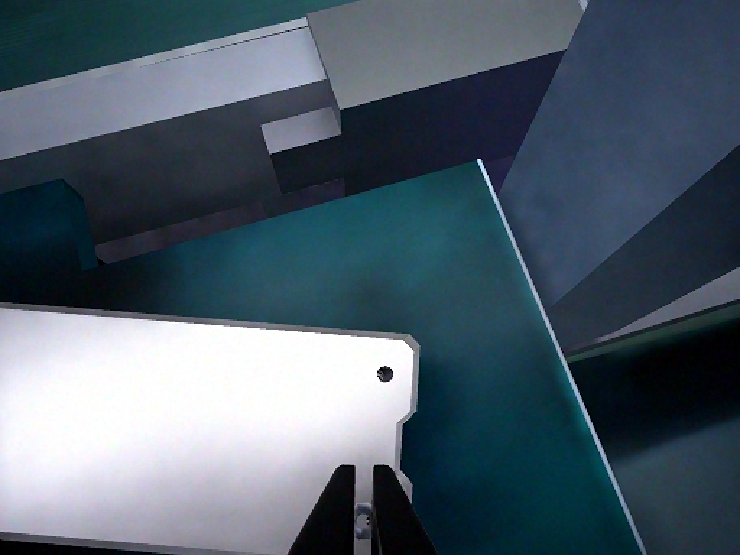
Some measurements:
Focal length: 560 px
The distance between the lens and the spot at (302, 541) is 8 centimeters.
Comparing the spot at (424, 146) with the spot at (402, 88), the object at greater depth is the spot at (424, 146).
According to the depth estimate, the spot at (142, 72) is 17 centimeters from the camera.
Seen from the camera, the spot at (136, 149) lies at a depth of 18 centimeters.
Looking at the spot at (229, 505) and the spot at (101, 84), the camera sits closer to the spot at (229, 505).
